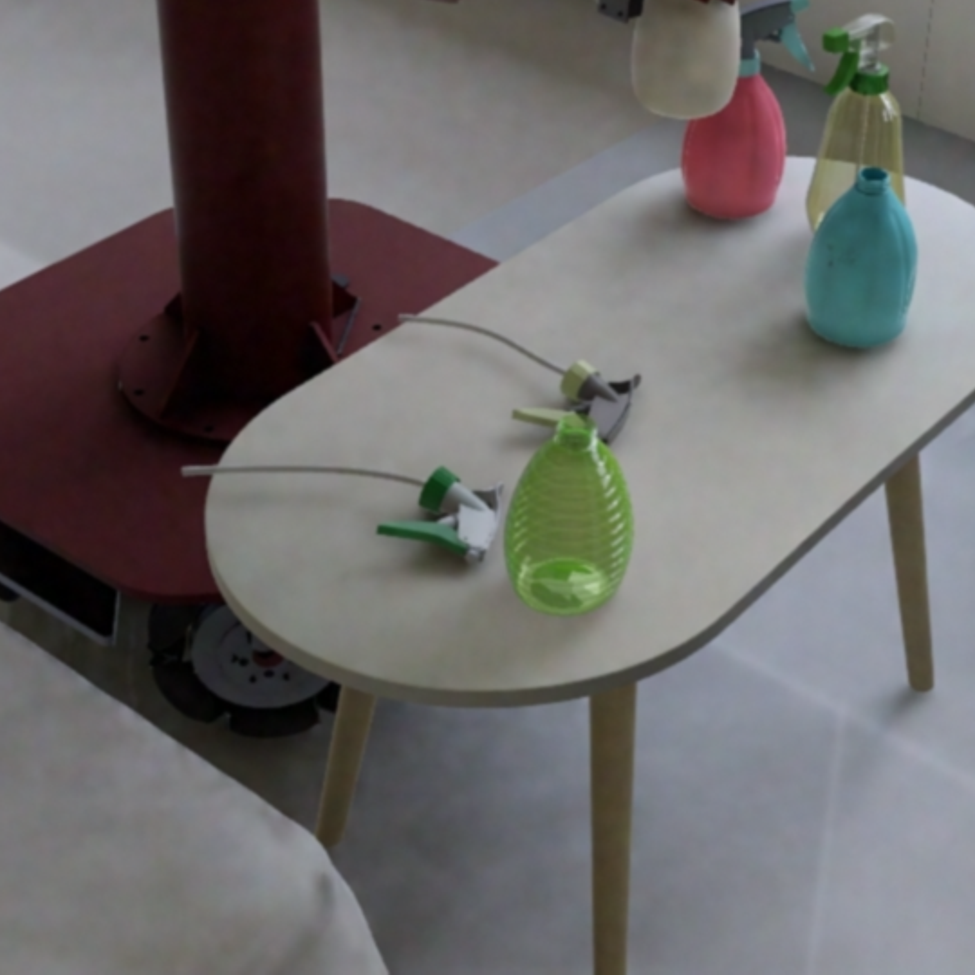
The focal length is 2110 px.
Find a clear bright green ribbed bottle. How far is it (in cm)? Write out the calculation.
Pixel: (591, 515)
Opposite edges: (568, 415), (568, 617)
Size in pixels = 617 − 415 = 202 px
Actual size ≈ 13.4 cm
Depth = focal length × actual size ÷ size in pixels = 2110 × 13.4 ÷ 202 = 140.0 cm
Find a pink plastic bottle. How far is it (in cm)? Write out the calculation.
Pixel: (723, 141)
Opposite edges: (682, 146), (784, 146)
Size in pixels = 784 − 682 = 102 px
Actual size ≈ 8.8 cm
Depth = focal length × actual size ÷ size in pixels = 2110 × 8.8 ÷ 102 = 182.0 cm
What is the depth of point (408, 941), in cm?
165.8
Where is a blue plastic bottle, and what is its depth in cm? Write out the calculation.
Pixel: (880, 289)
Opposite edges: (850, 346), (875, 168)
Size in pixels = √((875 − 850)² + (346 − 168)²) = 180 px
Actual size ≈ 14.3 cm
Depth = focal length × actual size ÷ size in pixels = 2110 × 14.3 ÷ 180 = 167.6 cm
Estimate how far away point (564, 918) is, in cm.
168.7
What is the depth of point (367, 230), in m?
2.12
